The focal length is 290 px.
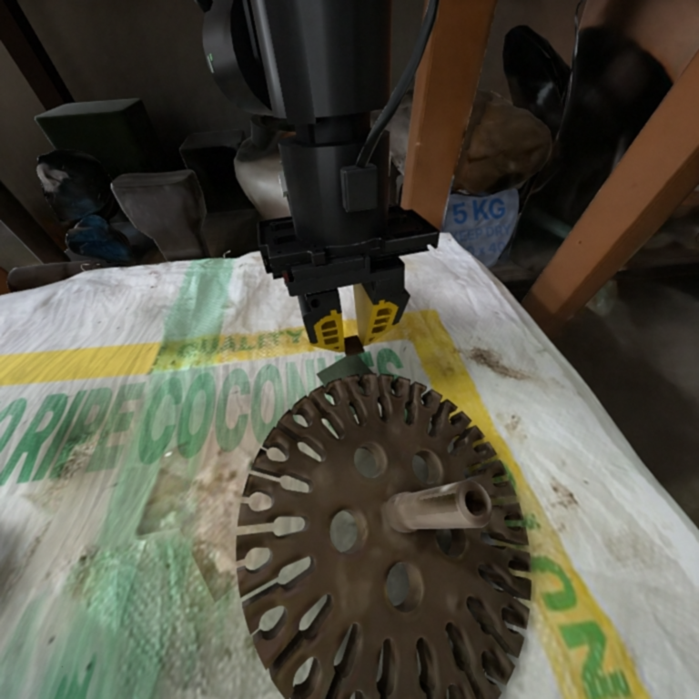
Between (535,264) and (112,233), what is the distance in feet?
2.820

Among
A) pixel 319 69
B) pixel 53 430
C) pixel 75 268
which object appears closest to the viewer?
pixel 319 69

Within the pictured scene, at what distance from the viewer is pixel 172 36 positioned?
0.638 meters

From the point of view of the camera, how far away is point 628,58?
355mm

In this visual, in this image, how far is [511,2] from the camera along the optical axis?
26.36 inches

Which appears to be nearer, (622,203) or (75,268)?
(622,203)

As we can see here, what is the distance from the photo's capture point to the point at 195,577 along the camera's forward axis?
184mm

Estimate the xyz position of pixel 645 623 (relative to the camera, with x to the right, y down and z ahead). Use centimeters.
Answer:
(16.7, 15.4, 16.4)

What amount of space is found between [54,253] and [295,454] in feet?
2.074

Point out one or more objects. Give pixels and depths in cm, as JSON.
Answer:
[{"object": "grey tapered block", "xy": [163, 211], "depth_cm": 39.8}, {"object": "brown slotted disc", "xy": [385, 537], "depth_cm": 15.5}]

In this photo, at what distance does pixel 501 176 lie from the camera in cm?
47.6

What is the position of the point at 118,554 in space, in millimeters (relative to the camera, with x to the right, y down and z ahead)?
(-153, 136, 194)

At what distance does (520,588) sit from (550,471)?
8.8 cm

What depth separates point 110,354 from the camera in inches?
12.24

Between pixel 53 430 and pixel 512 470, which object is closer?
pixel 512 470

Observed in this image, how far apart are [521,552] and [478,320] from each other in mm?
218

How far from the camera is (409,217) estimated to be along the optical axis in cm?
19.2

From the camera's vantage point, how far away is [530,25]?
0.702 meters
